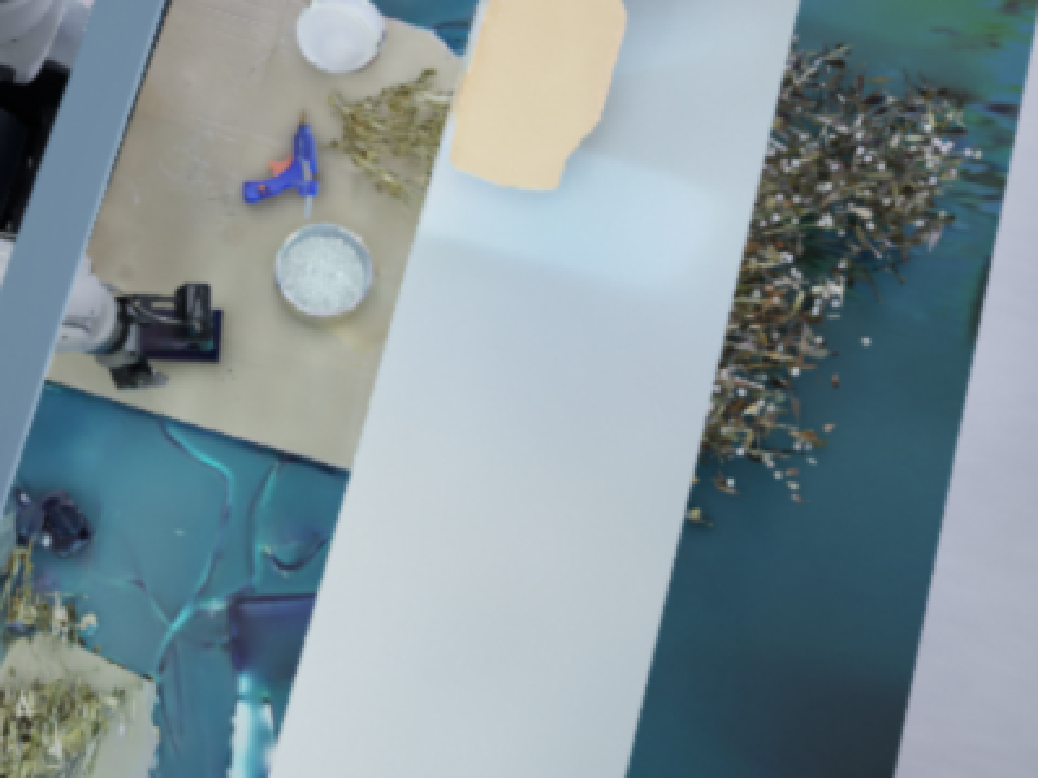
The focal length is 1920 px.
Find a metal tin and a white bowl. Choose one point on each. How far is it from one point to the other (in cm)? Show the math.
Metal tin: at (368, 274), depth ~ 246.6 cm
White bowl: at (329, 45), depth ~ 260.5 cm
Offset in the image plane ~ 32.4 cm
Depth offset = 260.5 - 246.6 = 13.9 cm
Total distance = sqrt(offset in the image plane**2 + depth offset**2) = sqrt(32.4**2 + 13.9**2) = 35.3 cm
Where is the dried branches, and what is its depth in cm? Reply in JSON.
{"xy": [35, 711], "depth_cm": 232.7}
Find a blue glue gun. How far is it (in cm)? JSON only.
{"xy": [297, 178], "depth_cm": 253.6}
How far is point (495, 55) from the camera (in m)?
2.035
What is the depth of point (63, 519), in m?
2.398
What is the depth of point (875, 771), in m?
2.405
